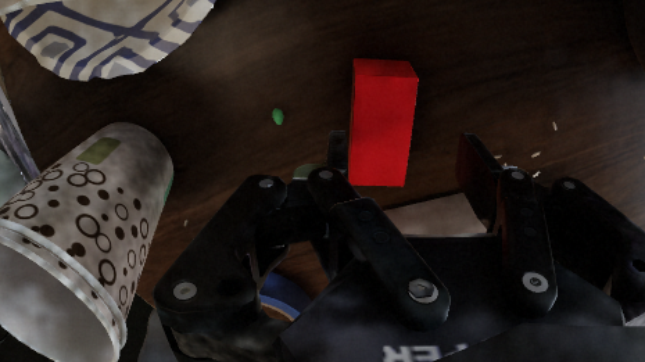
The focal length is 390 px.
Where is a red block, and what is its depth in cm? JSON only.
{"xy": [387, 111], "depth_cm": 18.0}
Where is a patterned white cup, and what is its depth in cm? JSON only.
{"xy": [85, 225], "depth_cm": 13.3}
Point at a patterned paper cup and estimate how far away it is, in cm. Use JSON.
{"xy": [32, 285], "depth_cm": 15.6}
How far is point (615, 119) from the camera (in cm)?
21.3
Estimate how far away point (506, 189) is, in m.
0.115
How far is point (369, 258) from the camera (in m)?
0.083
